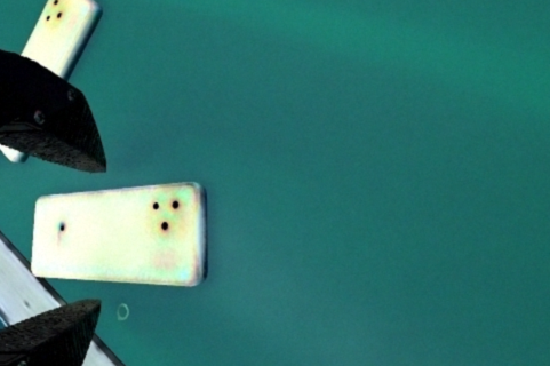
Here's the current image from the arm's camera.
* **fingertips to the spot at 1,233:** Left 3.8 inches, down 0.0 inches, forward 1.6 inches.
